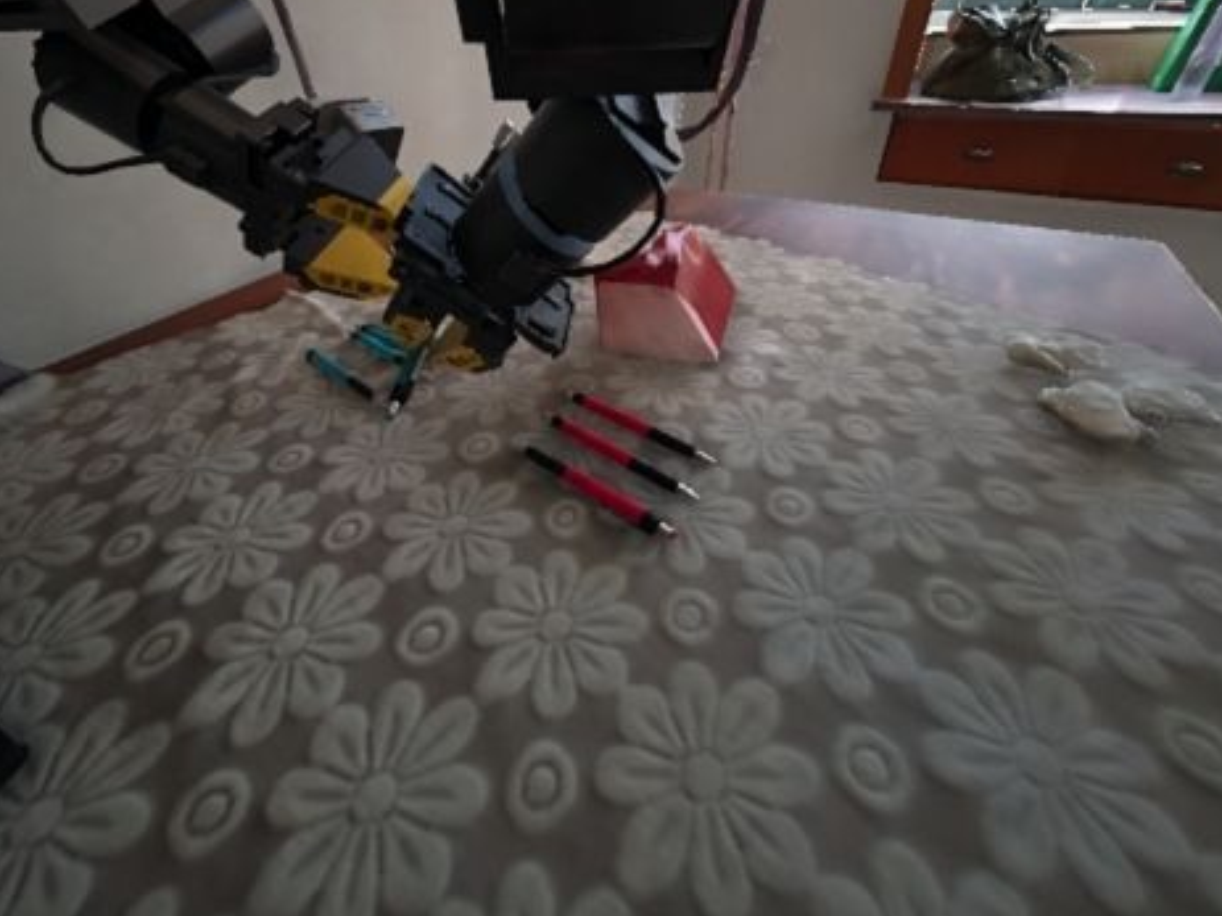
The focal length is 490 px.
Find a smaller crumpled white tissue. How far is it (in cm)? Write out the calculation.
Pixel: (1088, 352)
Edge pixels: (1006, 349), (1103, 360)
Size in pixels = sqrt((1103 - 1006)^2 + (360 - 349)^2) = 98 px
Actual size ≈ 8.4 cm
Distance = focal length * actual size / size in pixels = 490 * 8.4 / 98 = 42.0 cm
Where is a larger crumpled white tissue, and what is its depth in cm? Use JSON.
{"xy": [1088, 405], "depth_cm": 35.7}
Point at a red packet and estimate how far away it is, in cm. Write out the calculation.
Pixel: (676, 270)
Edge pixels: (665, 229), (665, 359)
Size in pixels = 359 - 229 = 130 px
Actual size ≈ 11.8 cm
Distance = focal length * actual size / size in pixels = 490 * 11.8 / 130 = 44.5 cm
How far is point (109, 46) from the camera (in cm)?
26.9
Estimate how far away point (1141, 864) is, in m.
0.182
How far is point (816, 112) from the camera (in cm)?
150.9
